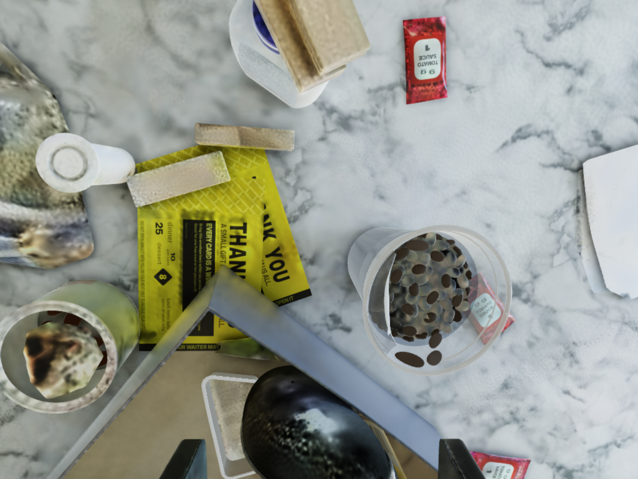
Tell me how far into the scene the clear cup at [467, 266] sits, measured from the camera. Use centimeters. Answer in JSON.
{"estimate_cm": 28.6}
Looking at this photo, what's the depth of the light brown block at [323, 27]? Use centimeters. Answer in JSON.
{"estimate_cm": 17.3}
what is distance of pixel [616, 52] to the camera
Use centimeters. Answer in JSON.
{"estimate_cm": 36.7}
